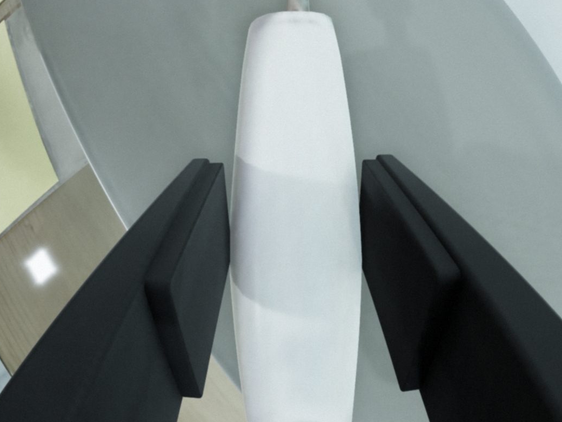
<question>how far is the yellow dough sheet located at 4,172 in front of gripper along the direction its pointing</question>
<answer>19.8 cm from the fingertips.</answer>
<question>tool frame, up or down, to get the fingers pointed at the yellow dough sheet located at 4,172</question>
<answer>You'd move down.</answer>
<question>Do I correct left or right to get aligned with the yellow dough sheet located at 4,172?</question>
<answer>The yellow dough sheet located at 4,172? left.</answer>
